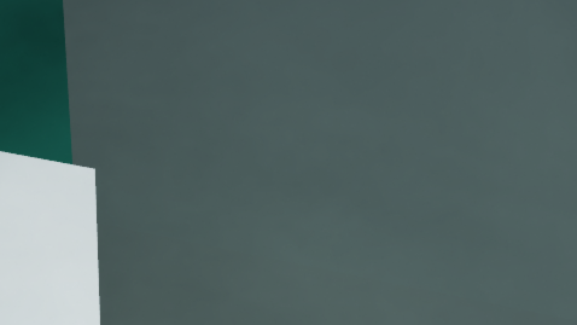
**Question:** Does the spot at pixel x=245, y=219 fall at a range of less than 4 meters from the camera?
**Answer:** yep

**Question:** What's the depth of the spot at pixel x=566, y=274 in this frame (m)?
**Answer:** 2.84 meters

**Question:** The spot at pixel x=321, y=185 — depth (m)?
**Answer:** 2.92 meters

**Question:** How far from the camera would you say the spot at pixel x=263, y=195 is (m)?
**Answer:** 2.88 meters

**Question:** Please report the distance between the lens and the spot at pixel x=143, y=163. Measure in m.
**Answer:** 2.89 meters

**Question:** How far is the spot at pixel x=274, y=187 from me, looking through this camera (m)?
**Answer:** 2.89 meters

